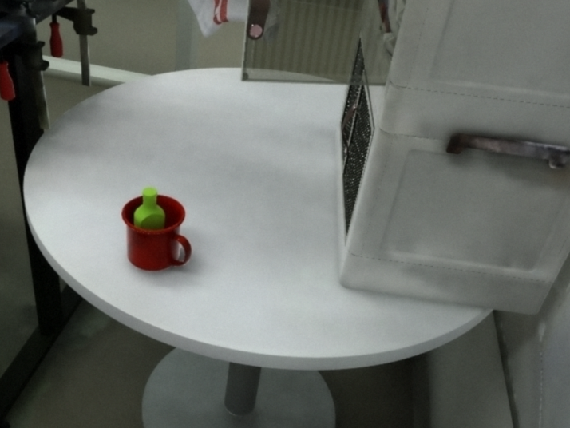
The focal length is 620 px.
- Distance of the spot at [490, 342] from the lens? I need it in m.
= 1.26
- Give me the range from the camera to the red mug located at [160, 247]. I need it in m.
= 0.89
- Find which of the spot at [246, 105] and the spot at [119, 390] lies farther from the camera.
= spot at [119, 390]
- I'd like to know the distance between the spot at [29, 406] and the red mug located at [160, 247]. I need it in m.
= 0.90
